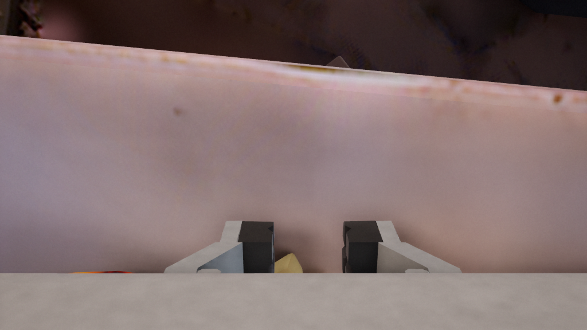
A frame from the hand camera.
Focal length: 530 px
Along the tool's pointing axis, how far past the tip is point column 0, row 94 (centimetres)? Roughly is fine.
About 2cm, forward only.
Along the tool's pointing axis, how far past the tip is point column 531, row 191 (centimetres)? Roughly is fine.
About 2cm, forward only.
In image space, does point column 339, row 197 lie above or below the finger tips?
Point column 339, row 197 appears above the finger tips in the photo.
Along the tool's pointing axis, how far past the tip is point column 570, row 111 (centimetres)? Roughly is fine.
About 2cm, forward only.
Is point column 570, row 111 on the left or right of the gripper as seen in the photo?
Should be right.
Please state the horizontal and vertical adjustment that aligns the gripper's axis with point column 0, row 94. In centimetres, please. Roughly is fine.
It's 10cm left and 4cm up in the gripper's frame.
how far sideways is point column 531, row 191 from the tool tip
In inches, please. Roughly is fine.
That's 3in right.
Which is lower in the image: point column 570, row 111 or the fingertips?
The fingertips are lower in the image.
